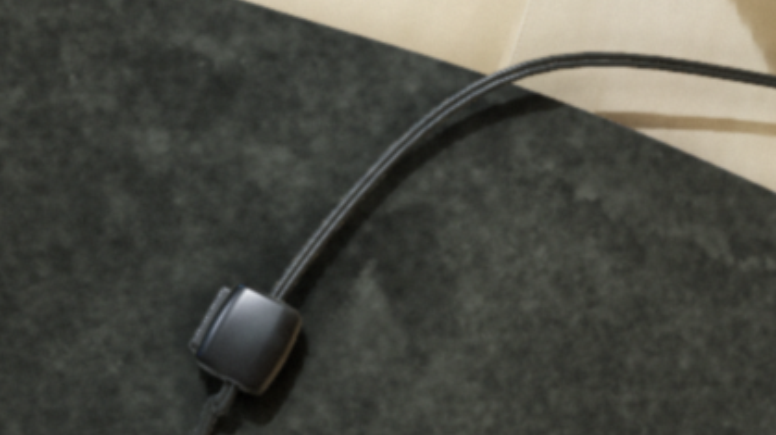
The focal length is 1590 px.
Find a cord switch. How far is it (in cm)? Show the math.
Location: (263, 337)
Endpoints: (205, 315), (287, 358)
Apparent size = sqrt((287 - 205)**2 + (358 - 315)**2) = 93 px
Real size ~ 2.0 cm
Depth = focal length * real size / apparent size = 1590 * 2.0 / 93 = 34.2 cm
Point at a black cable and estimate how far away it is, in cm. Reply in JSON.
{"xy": [347, 206], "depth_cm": 36.4}
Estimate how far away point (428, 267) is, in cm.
37.0
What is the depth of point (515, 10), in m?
0.402
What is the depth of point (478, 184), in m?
0.375
